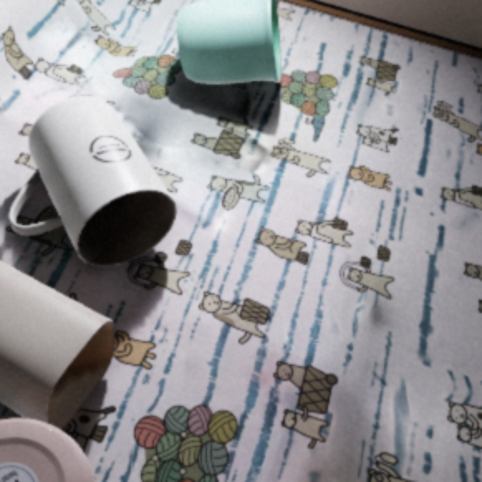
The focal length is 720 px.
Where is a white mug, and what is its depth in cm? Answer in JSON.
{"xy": [98, 168], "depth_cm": 50.9}
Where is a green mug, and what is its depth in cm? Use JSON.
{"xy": [211, 37], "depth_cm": 64.7}
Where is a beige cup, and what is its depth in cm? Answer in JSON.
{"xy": [40, 371], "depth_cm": 41.1}
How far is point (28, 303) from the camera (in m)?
0.438
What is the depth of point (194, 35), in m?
0.651
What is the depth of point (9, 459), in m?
0.351
